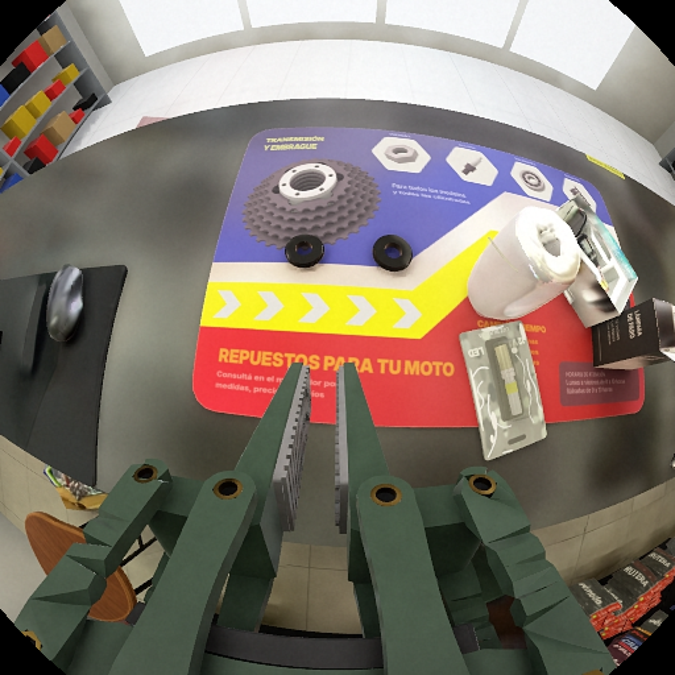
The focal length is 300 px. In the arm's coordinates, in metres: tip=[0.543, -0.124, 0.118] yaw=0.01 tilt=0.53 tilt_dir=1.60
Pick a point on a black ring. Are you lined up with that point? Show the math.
Black ring: at (400, 245)
Spot straight below the gripper: (333, 398)
Offset right in the image ≈ 0.070 m
Offset up in the image ≈ 0.153 m
Image right, in the arm's axes = (cos(yaw), sin(yaw)) = (cos(0.01), sin(0.01)) = (1.000, 0.010)
Image up, in the arm's axes = (-sin(yaw), cos(yaw)) = (-0.010, 1.000)
Move = offset right × image right + offset up × image up = 0.070 × (1.000, 0.010) + 0.153 × (-0.010, 1.000) = (0.068, 0.154) m
New position = tip + move = (0.543, -0.124) + (0.068, 0.154) = (0.611, 0.030) m
Length of the move = √(0.068² + 0.154²) = 0.168 m
Lined up (within 0.02 m)? 0.168 ≥ 0.02, so no
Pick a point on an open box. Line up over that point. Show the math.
Open box: at (587, 295)
Spot straight below the gripper: (333, 398)
Offset right in the image ≈ 0.295 m
Offset up in the image ≈ 0.098 m
Image right, in the arm's axes = (cos(yaw), sin(yaw)) = (cos(0.01), sin(0.01)) = (1.000, 0.010)
Image up, in the arm's axes = (-sin(yaw), cos(yaw)) = (-0.010, 1.000)
Move = offset right × image right + offset up × image up = 0.295 × (1.000, 0.010) + 0.098 × (-0.010, 1.000) = (0.294, 0.101) m
New position = tip + move = (0.543, -0.124) + (0.294, 0.101) = (0.837, -0.023) m
Length of the move = √(0.294² + 0.101²) = 0.311 m
Lined up to begin with (within 0.02 m)? 0.311 ≥ 0.02, so no
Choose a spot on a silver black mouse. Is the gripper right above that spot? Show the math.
Silver black mouse: at (63, 299)
Spot straight below the gripper: (333, 398)
Offset right in the image ≈ -0.349 m
Offset up in the image ≈ 0.101 m
Image right, in the arm's axes = (cos(yaw), sin(yaw)) = (cos(0.01), sin(0.01)) = (1.000, 0.010)
Image up, in the arm's axes = (-sin(yaw), cos(yaw)) = (-0.010, 1.000)
Move = offset right × image right + offset up × image up = -0.349 × (1.000, 0.010) + 0.101 × (-0.010, 1.000) = (-0.350, 0.098) m
New position = tip + move = (0.543, -0.124) + (-0.350, 0.098) = (0.193, -0.026) m
Length of the move = √((-0.350)² + 0.098²) = 0.363 m
Lined up (within 0.02 m)? 0.363 ≥ 0.02, so no
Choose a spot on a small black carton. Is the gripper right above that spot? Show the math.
Small black carton: at (628, 340)
Spot straight below the gripper: (333, 398)
Offset right in the image ≈ 0.323 m
Offset up in the image ≈ 0.038 m
Image right, in the arm's axes = (cos(yaw), sin(yaw)) = (cos(0.01), sin(0.01)) = (1.000, 0.010)
Image up, in the arm's axes = (-sin(yaw), cos(yaw)) = (-0.010, 1.000)
Move = offset right × image right + offset up × image up = 0.323 × (1.000, 0.010) + 0.038 × (-0.010, 1.000) = (0.323, 0.041) m
New position = tip + move = (0.543, -0.124) + (0.323, 0.041) = (0.866, -0.083) m
Length of the move = √(0.323² + 0.041²) = 0.326 m
Lined up (within 0.02 m)? 0.326 ≥ 0.02, so no
